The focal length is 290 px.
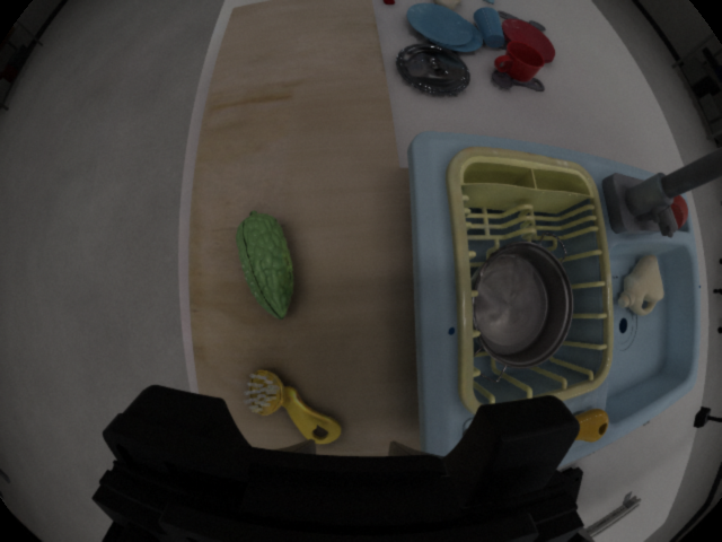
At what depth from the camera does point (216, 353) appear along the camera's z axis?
0.820 ft

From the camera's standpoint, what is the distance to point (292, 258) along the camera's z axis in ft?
0.860

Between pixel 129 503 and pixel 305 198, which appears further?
pixel 305 198

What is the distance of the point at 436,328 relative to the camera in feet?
0.575

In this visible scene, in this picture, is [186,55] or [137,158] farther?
[186,55]

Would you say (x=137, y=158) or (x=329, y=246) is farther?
(x=137, y=158)

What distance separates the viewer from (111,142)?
104.2 cm

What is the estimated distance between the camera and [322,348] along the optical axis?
25.5 centimetres

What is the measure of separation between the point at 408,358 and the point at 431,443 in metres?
0.094

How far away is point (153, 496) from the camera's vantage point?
0.028m

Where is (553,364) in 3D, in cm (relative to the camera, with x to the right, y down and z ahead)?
(18.3, 8.9, 22.8)

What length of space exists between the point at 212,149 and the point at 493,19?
418 millimetres

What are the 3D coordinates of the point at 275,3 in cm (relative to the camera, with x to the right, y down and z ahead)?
(-12.9, -40.4, 30.1)

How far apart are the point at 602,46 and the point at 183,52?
1861 mm

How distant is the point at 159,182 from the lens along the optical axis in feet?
3.369

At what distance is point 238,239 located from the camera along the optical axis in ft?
0.747

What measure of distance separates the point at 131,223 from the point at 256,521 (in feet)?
4.649
